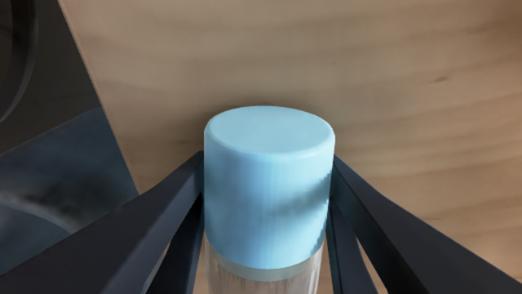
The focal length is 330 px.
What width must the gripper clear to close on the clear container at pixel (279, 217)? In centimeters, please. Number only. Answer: 3.8
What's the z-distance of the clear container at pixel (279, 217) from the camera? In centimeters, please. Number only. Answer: 9.1
